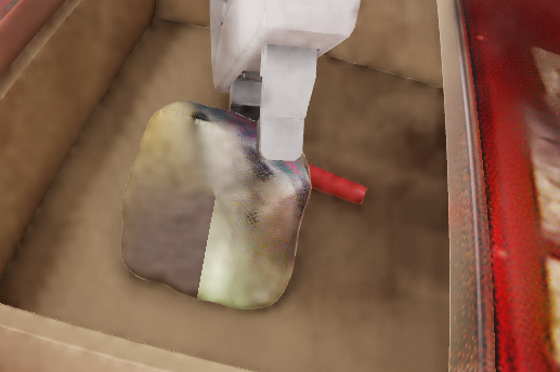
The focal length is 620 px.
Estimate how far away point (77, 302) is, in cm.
31.1
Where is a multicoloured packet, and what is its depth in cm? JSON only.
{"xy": [178, 235], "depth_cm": 32.2}
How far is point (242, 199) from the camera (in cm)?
32.7
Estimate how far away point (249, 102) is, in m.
0.355
